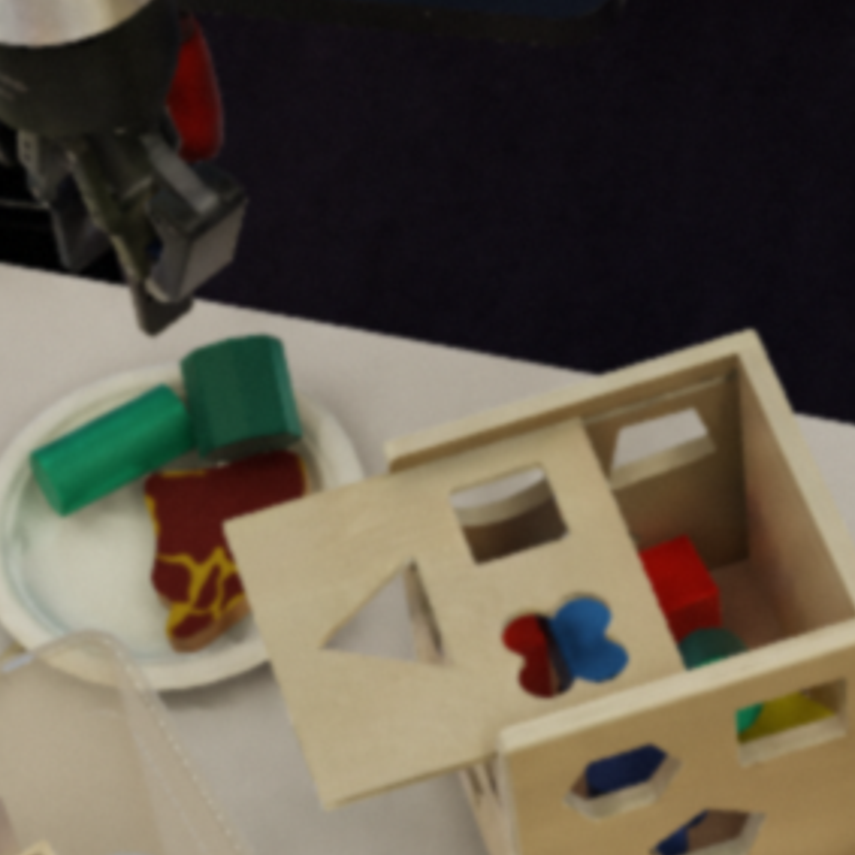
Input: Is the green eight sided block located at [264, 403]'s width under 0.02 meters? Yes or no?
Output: No
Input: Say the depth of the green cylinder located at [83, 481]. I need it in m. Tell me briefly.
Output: 1.8 meters or so.
